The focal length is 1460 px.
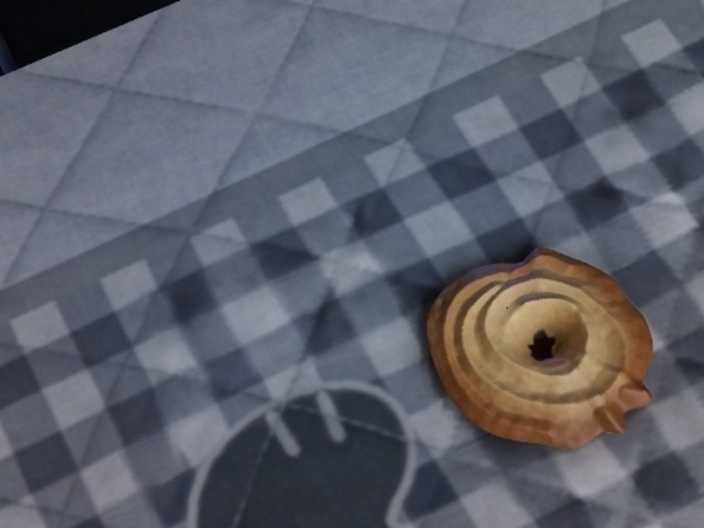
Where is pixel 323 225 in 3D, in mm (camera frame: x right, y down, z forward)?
(-6, -8, 312)

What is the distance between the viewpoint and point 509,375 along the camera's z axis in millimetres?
285

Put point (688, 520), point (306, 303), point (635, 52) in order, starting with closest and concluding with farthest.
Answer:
point (688, 520)
point (306, 303)
point (635, 52)

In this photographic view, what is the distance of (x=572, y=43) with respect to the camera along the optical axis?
32.8 centimetres

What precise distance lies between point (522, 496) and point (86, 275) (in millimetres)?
103

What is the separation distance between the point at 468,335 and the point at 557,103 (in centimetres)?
6.3

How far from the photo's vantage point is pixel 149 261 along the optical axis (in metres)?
0.311

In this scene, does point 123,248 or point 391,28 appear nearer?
point 123,248

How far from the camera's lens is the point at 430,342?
29.4 cm

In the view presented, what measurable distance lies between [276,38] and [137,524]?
11.7 centimetres

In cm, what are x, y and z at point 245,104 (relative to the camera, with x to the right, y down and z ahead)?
(-2.4, -3.6, 32.7)

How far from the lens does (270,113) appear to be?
0.326 meters

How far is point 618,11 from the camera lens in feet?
1.085

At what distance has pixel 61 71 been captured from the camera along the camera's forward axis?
33.5cm

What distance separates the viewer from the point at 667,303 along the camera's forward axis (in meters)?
0.298

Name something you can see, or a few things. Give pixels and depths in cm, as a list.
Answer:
- ring shaped brown cookie (526,345): 29.4 cm

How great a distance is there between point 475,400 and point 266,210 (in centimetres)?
6.5

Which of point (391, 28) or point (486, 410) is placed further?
point (391, 28)
